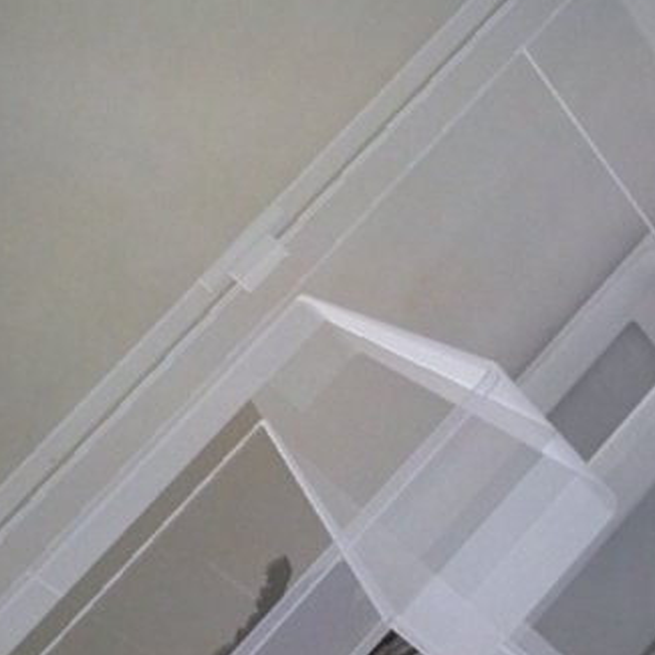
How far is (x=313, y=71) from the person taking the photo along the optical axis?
25.3cm

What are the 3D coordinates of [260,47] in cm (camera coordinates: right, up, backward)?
(-2.9, 12.1, -24.5)

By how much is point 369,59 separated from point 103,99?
118mm

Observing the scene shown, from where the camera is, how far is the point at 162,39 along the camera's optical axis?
0.763 ft

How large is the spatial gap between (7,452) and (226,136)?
6.51 inches

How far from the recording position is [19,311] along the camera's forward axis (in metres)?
0.232

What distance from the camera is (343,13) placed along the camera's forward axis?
9.96 inches

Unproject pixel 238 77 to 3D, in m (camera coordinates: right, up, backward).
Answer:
(-0.038, 0.107, -0.244)

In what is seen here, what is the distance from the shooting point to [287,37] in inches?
9.74

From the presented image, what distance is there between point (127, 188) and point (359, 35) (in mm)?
124

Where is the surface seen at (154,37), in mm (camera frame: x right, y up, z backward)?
(-72, 119, -232)

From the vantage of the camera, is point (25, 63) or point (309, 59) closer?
point (25, 63)

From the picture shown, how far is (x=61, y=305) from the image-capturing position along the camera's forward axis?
0.777ft

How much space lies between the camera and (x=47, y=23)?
0.219 metres

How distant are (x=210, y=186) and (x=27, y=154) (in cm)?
7.4

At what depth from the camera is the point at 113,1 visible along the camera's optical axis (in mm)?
225

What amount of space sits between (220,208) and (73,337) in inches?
3.31

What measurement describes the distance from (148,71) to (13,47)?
0.167ft

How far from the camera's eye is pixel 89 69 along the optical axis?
0.226 meters
